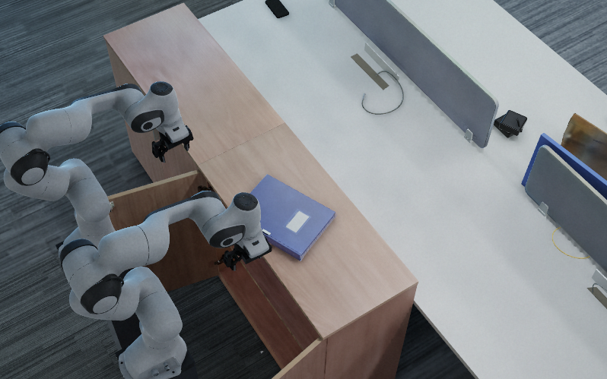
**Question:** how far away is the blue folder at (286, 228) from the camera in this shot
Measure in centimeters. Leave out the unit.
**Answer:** 307

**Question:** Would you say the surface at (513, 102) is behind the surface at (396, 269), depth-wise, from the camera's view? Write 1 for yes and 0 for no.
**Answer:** 1

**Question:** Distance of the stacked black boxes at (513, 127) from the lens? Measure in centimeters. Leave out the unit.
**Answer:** 353

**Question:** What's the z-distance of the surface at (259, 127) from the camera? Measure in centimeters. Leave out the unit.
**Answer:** 341

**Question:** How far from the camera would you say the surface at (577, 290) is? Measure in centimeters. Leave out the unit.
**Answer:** 315

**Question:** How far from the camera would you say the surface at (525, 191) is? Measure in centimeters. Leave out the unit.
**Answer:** 342

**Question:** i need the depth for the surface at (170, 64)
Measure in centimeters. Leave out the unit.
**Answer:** 362

